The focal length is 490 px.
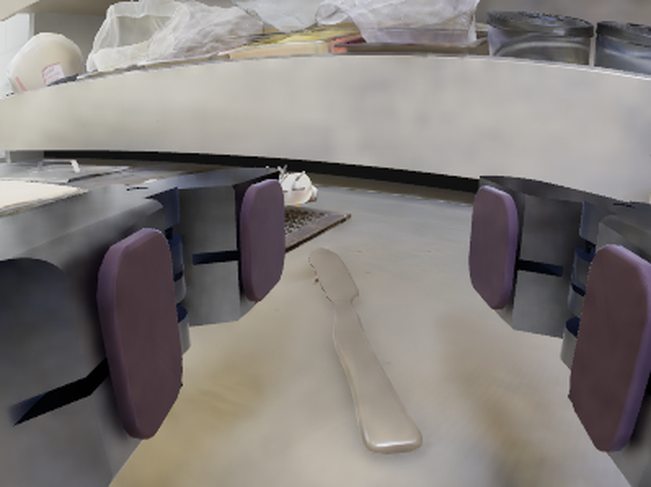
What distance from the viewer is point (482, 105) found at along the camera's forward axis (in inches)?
17.33

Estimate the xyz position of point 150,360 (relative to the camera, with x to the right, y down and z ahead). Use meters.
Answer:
(-0.026, 0.017, 0.069)

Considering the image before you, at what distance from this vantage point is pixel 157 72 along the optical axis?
63.1 cm

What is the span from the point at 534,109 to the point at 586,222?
0.374 meters

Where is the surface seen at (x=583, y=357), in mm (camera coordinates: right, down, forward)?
(42, 18, 71)

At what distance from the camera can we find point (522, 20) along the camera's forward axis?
405 mm

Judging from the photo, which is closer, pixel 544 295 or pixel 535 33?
pixel 544 295

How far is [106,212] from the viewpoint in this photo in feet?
0.233

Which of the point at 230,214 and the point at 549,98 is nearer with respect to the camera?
the point at 230,214

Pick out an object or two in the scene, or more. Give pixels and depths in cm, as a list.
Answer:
- table knife [384,416]: 14.4 cm
- food tray [433,4]: 38.3 cm

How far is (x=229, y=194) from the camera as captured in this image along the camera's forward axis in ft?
0.364

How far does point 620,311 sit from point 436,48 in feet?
1.495

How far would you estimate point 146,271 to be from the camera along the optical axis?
6.9 cm

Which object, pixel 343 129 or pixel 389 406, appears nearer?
pixel 389 406

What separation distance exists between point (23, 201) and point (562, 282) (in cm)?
54.5

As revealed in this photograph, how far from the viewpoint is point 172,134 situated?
0.672 metres

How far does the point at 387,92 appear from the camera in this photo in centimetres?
48.4

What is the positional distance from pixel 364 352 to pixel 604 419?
12.7 centimetres
